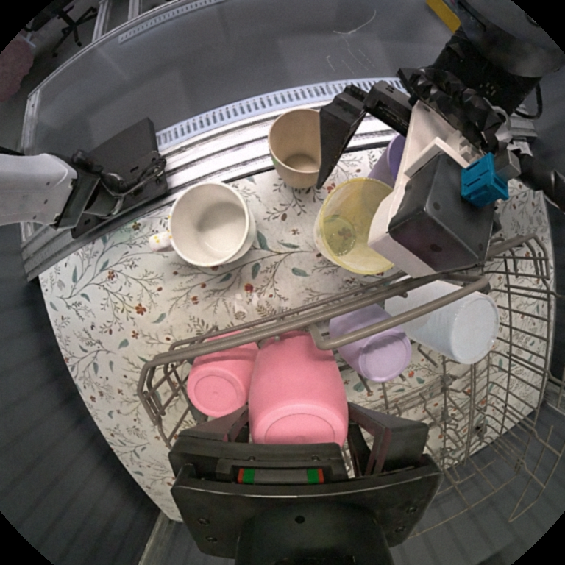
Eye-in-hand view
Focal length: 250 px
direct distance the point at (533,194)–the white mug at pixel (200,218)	0.665m
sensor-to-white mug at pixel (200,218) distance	0.320m
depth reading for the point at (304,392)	0.133m
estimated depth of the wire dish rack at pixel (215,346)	0.192m
